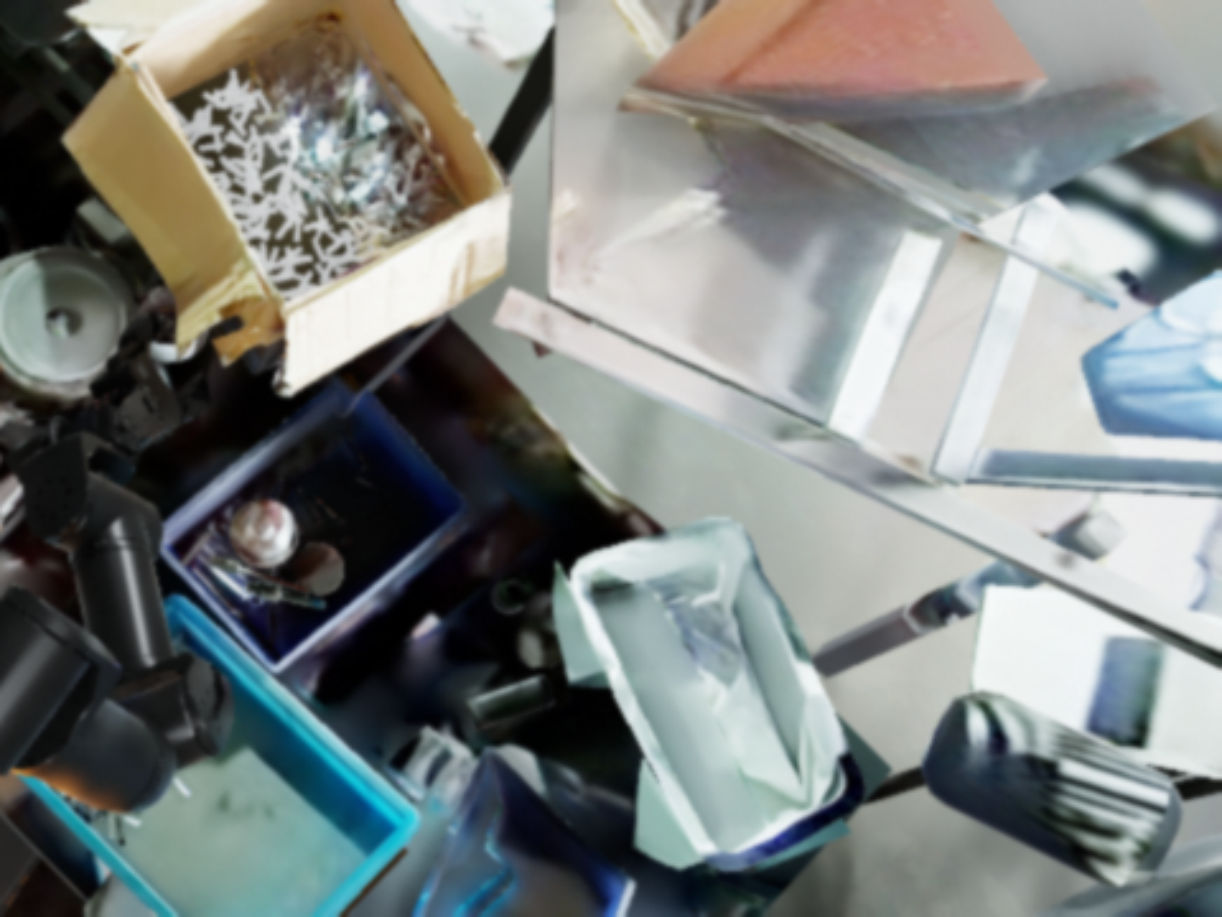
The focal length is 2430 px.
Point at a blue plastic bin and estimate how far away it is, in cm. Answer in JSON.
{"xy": [388, 533], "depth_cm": 267.1}
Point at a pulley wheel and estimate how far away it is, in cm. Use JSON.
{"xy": [92, 278], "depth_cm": 259.4}
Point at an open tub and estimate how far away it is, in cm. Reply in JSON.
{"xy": [693, 683], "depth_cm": 263.6}
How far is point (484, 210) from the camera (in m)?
2.39
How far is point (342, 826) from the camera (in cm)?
247.2
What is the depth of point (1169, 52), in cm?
271.1
